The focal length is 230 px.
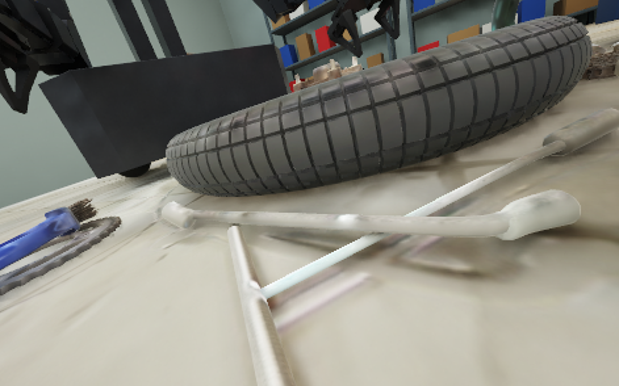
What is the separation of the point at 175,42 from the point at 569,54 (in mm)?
934

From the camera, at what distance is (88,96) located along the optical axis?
449mm

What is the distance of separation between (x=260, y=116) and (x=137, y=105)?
489 mm

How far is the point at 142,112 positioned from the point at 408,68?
0.572 metres

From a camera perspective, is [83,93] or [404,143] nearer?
[404,143]

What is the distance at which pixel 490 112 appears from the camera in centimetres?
16.8

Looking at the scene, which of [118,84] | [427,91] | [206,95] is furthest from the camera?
[206,95]

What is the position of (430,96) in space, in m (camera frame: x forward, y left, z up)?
(0.157, -0.079, 0.064)

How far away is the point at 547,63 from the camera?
172mm

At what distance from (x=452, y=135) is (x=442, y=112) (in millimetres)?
22

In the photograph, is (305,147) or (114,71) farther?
(114,71)

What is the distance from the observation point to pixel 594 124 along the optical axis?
0.148 meters

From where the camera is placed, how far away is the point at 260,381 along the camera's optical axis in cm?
6.2

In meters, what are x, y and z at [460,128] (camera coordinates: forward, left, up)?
(0.172, -0.108, 0.047)

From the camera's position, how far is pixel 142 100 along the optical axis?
50.4cm

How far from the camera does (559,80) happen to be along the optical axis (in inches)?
7.19

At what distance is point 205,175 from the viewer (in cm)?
21.8
